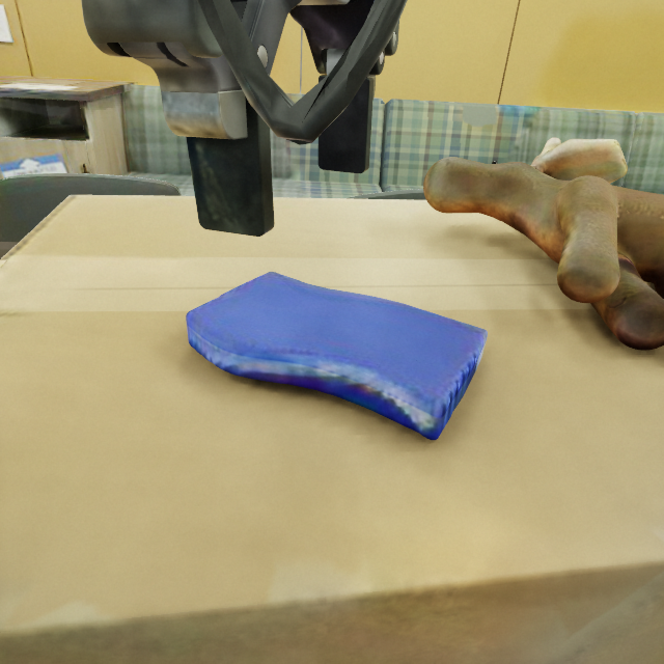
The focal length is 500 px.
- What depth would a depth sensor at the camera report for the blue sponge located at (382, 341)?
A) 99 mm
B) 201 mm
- B
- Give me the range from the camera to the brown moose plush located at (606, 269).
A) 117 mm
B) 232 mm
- B
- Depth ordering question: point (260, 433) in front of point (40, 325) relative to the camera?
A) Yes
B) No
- A
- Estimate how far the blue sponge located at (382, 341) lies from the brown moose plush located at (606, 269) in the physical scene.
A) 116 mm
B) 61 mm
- A
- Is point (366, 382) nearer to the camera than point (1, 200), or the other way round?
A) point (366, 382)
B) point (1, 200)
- A
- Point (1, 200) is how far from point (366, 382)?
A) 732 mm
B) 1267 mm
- B
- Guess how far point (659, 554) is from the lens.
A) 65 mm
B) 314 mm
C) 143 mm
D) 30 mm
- C
